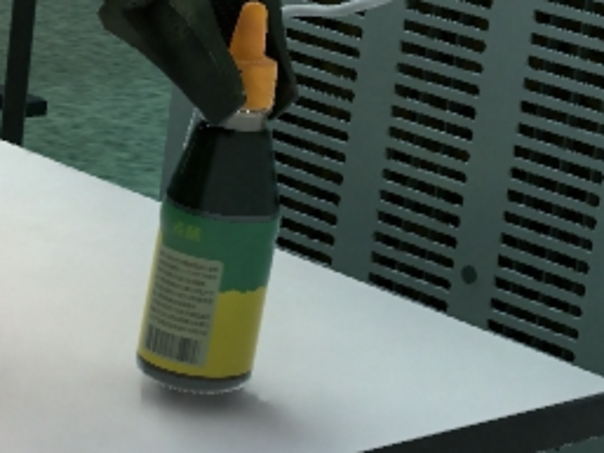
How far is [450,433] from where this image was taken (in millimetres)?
1083

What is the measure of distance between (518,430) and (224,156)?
0.21m

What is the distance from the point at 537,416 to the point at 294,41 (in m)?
0.49

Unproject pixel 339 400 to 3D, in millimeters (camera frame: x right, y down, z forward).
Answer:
(18, 83, 1104)

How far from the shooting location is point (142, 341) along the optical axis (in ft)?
3.54

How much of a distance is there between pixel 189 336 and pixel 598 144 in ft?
1.32

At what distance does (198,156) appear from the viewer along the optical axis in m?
1.05

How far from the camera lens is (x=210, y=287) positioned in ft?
3.45

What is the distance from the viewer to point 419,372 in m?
1.16

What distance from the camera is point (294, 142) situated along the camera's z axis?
1576 mm

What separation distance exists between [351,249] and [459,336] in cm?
31.2

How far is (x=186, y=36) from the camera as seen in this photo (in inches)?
40.91

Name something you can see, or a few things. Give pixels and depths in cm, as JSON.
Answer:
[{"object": "sauce bottle", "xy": [189, 322], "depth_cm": 105.8}]

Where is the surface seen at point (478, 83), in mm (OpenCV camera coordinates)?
(110, -89, 1439)

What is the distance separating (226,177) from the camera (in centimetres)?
104.4
